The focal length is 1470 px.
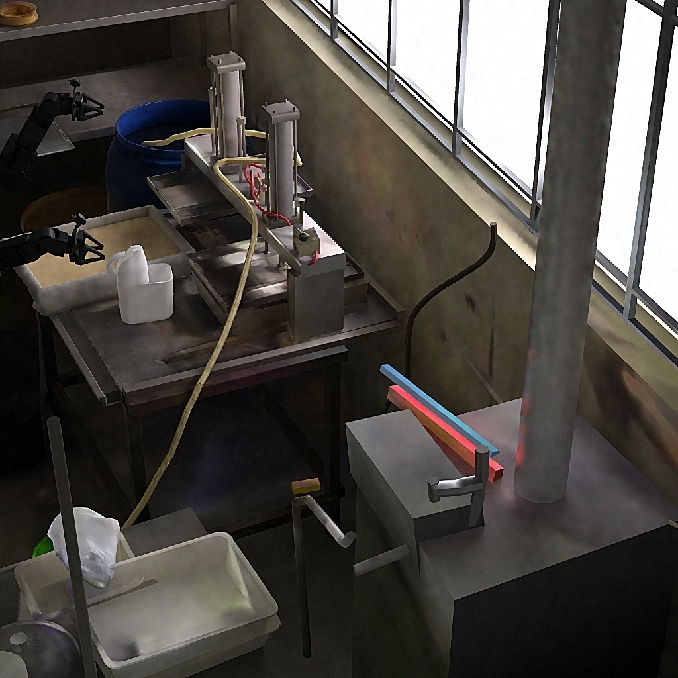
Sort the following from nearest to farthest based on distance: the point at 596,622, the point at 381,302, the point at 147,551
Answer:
the point at 596,622 < the point at 147,551 < the point at 381,302

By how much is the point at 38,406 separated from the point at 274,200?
126.8 centimetres

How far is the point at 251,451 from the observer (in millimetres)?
5357

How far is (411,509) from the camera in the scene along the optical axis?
3.31 meters

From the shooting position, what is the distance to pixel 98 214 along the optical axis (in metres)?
6.23

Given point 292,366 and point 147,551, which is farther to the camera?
point 292,366

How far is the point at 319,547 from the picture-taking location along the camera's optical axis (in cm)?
492.1

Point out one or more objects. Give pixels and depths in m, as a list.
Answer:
- yellow hose (203, 379): 4.312 m
- white plastic scoop jug (142, 300): 4.536 m

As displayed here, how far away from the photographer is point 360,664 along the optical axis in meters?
3.91

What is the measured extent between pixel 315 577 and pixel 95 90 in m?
2.34

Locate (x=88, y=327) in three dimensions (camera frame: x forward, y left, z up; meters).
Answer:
(4.572, 0.777, 0.036)

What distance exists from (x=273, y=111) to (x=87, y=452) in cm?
141.6

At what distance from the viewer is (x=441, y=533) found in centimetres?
332.7

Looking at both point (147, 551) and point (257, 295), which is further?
point (257, 295)

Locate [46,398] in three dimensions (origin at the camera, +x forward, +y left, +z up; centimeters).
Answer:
(562.4, 111.5, -22.6)

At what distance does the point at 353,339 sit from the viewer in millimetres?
4545

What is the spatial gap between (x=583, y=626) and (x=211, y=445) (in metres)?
2.26

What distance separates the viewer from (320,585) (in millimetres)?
4769
